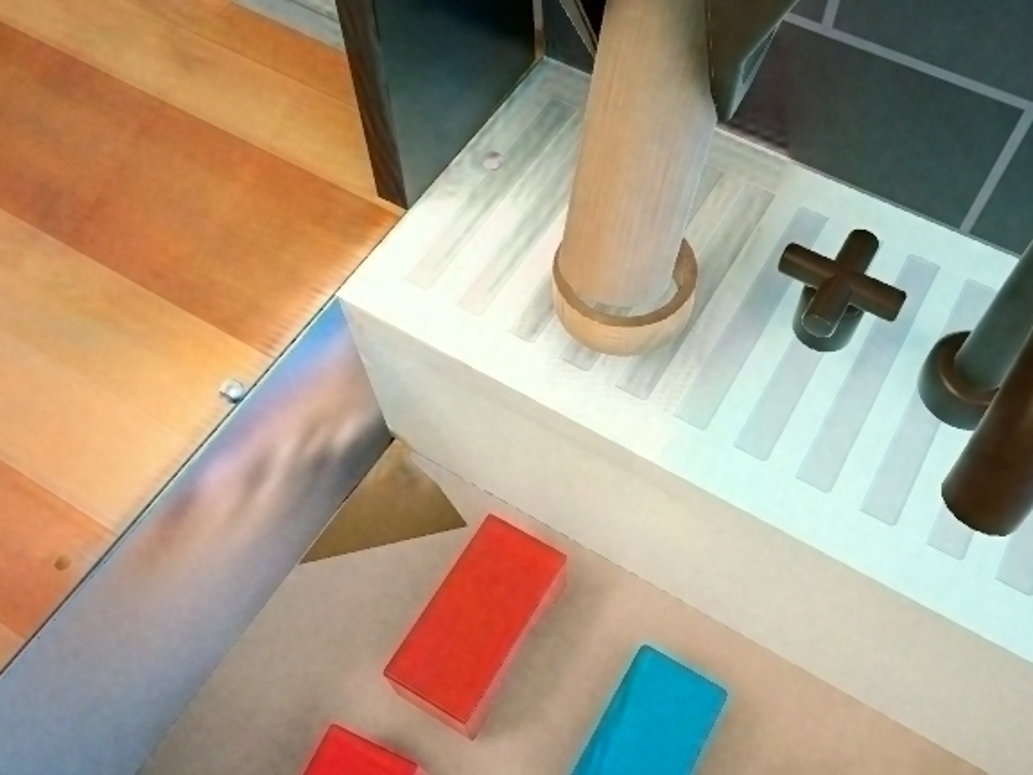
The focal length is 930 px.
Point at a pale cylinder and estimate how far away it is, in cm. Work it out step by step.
Position in the image: (637, 169)
Endpoints: (581, 139), (704, 161)
Apparent span = √((704 − 581)² + (161 − 139)²) = 125 px
Actual span ≈ 2.8 cm
Distance from the camera = focal length × actual span / apparent span = 930 × 2.8 / 125 = 20.8 cm
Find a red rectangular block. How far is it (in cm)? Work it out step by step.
Position in the image: (474, 643)
Endpoints: (424, 712), (534, 536)
Apparent span = √((534 − 424)² + (712 − 536)²) = 208 px
Actual span ≈ 6.3 cm
Distance from the camera = focal length × actual span / apparent span = 930 × 6.3 / 208 = 28.2 cm
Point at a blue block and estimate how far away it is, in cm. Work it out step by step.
Position in the image: (650, 702)
Endpoints: (606, 707), (697, 757)
Apparent span = √((697 − 606)² + (757 − 707)²) = 104 px
Actual span ≈ 3.0 cm
Distance from the camera = focal length × actual span / apparent span = 930 × 3.0 / 104 = 26.8 cm
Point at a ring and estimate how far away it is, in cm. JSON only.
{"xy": [585, 318], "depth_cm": 25.0}
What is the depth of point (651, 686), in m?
0.278
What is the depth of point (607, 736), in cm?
27.0
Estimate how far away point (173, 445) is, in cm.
24.5
